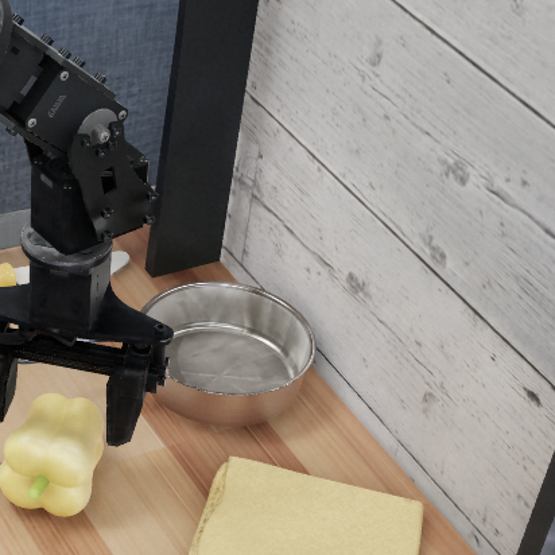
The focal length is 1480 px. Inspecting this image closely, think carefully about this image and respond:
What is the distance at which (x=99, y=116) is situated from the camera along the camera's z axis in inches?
23.70

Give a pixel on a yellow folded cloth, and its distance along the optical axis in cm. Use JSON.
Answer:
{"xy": [333, 534], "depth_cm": 72.4}

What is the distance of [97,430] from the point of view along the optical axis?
72.8 centimetres

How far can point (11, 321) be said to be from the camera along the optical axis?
0.673m

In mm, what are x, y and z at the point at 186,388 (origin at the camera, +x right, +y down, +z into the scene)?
(-48, 58, 771)

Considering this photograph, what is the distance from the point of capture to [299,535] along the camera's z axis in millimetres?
721

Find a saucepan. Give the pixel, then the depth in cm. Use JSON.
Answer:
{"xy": [264, 353], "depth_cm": 84.3}

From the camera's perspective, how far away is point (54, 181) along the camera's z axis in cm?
62.2

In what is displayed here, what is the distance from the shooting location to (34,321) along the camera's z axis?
66.9 cm

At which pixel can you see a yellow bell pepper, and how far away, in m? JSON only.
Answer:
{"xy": [39, 454], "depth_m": 0.694}

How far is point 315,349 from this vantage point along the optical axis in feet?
2.641

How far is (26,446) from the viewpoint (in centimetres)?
69.4
